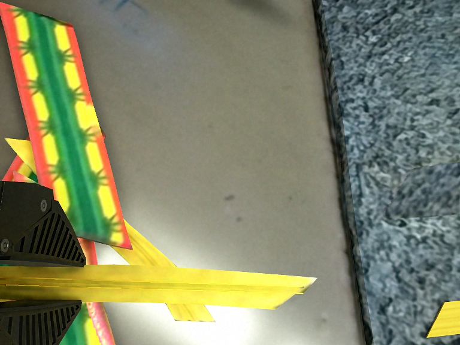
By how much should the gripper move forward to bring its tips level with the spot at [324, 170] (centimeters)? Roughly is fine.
12 cm
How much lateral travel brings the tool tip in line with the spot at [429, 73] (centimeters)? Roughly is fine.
Right by 24 cm
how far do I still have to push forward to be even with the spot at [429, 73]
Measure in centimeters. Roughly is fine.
10 cm
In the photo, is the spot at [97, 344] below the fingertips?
Yes
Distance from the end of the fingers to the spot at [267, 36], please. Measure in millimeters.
260 mm
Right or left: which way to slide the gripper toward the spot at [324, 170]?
Right
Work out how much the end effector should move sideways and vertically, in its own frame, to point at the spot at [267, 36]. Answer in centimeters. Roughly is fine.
Right by 11 cm, then up by 21 cm
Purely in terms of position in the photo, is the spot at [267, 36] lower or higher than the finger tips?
Higher
